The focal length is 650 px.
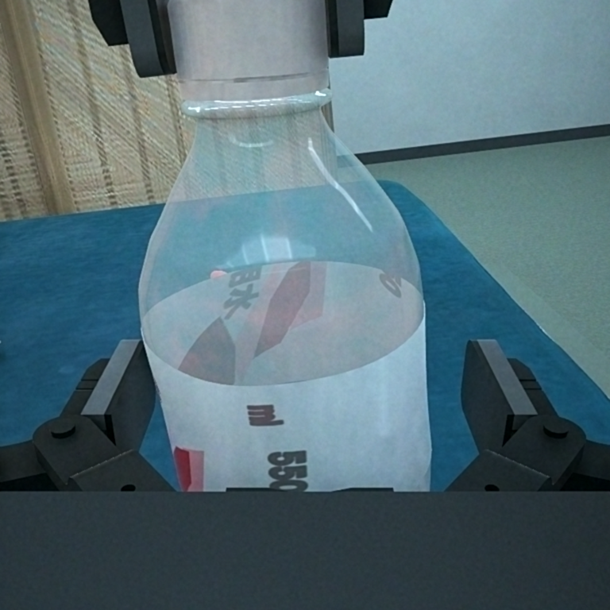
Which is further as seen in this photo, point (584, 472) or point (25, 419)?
point (25, 419)

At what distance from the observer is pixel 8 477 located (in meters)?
0.127

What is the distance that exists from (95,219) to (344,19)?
2.665 feet

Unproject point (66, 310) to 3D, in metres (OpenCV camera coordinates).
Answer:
(-0.217, 0.005, 0.586)

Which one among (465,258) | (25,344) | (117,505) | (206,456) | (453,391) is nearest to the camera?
(117,505)

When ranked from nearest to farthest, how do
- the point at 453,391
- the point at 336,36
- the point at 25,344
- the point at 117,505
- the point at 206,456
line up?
the point at 117,505, the point at 336,36, the point at 206,456, the point at 453,391, the point at 25,344

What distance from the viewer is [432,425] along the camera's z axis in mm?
370

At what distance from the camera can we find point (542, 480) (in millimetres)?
111

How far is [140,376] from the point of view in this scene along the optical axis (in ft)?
0.538

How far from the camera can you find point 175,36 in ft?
0.422

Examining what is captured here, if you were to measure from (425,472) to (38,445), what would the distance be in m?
0.090

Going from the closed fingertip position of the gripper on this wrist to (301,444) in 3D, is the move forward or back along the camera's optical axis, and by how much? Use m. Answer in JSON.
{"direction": "back", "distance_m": 0.046}

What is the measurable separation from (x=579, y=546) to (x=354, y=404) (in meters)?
0.119

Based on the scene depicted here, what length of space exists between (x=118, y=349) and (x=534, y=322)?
378mm

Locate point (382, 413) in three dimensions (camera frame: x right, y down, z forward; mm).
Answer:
(17, 24, 142)

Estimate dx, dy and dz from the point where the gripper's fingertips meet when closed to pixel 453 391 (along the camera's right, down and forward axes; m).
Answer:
(0.091, 0.039, 0.216)

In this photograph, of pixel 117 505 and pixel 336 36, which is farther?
pixel 336 36

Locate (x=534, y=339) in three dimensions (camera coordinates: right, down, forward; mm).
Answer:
(160, 24, 450)

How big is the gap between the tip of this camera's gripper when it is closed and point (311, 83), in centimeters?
8.0

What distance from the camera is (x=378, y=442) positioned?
144mm

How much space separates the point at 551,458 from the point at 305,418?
0.160 feet

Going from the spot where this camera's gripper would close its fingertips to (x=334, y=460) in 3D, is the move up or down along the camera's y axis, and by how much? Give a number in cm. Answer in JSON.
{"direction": "down", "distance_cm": 1.8}

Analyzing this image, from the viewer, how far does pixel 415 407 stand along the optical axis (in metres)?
0.153

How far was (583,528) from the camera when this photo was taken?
20 millimetres

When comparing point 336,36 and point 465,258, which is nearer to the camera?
point 336,36

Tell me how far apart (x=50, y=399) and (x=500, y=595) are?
18.18 inches

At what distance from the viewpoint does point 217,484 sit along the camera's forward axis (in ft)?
0.481
